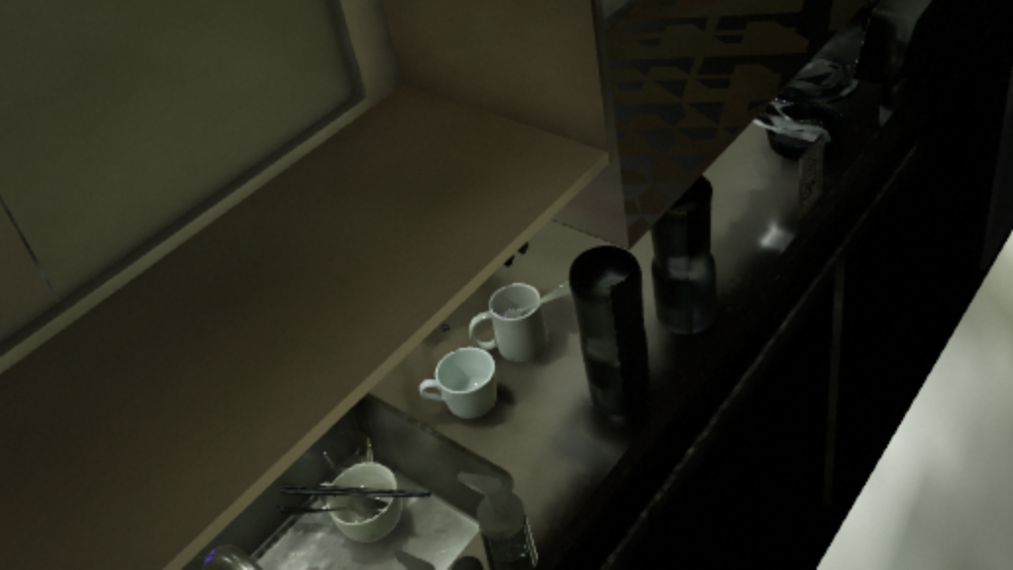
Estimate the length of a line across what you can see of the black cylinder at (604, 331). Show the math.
Real size ≈ 9.1 cm
Edge pixels: (579, 333), (644, 328)
Size in pixels = √((644 - 579)² + (333 - 328)²) = 65 px
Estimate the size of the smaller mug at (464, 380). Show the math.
Real size ≈ 9.8 cm
Edge pixels: (449, 408), (481, 349)
Size in pixels = √((481 - 449)² + (408 - 349)²) = 67 px
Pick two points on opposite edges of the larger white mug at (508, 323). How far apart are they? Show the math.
Real size ≈ 11.5 cm
Edge pixels: (508, 285), (508, 359)
Size in pixels = 359 - 285 = 74 px
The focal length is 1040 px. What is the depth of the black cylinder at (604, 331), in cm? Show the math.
Depth = focal length × real size / size in pixels = 1040 × 9.1 / 65 = 145.6 cm
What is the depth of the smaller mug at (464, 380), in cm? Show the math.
Depth = focal length × real size / size in pixels = 1040 × 9.8 / 67 = 152.1 cm
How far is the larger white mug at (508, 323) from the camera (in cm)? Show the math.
Depth = focal length × real size / size in pixels = 1040 × 11.5 / 74 = 161.6 cm
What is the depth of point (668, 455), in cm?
140.3
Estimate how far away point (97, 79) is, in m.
0.929
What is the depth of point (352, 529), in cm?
156.4
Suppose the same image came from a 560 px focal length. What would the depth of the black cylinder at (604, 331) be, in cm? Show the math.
Depth = focal length × real size / size in pixels = 560 × 9.1 / 65 = 78.4 cm
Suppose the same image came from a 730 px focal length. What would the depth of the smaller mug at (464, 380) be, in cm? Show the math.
Depth = focal length × real size / size in pixels = 730 × 9.8 / 67 = 106.8 cm
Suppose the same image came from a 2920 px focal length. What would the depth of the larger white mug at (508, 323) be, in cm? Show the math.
Depth = focal length × real size / size in pixels = 2920 × 11.5 / 74 = 453.8 cm
